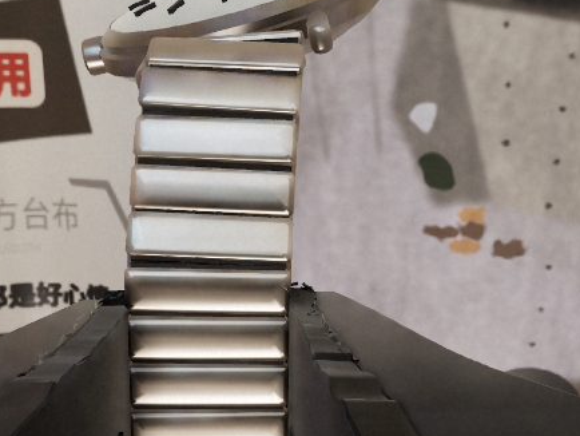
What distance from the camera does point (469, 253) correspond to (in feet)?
0.609

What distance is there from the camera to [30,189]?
0.608ft

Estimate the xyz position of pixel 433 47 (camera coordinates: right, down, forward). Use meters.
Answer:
(0.024, -0.029, 0.173)

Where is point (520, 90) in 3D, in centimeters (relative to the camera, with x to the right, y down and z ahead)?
(3.9, -2.2, 17.4)

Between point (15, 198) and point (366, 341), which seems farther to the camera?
point (15, 198)

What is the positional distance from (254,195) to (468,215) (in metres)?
0.103

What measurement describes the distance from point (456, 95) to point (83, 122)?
66 mm

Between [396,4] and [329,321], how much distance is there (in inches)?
4.15

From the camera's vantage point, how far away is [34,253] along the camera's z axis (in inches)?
7.47

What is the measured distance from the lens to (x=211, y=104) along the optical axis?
0.088 m

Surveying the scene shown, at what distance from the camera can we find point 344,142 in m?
0.180

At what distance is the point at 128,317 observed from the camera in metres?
0.086

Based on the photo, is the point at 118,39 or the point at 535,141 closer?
the point at 118,39

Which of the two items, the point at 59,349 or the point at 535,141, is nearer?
the point at 59,349

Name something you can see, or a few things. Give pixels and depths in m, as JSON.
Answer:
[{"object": "silver metal band watch", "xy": [231, 162], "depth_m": 0.087}]

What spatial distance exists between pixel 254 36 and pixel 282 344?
29mm

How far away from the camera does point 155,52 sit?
0.296 ft

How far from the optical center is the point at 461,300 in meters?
0.189
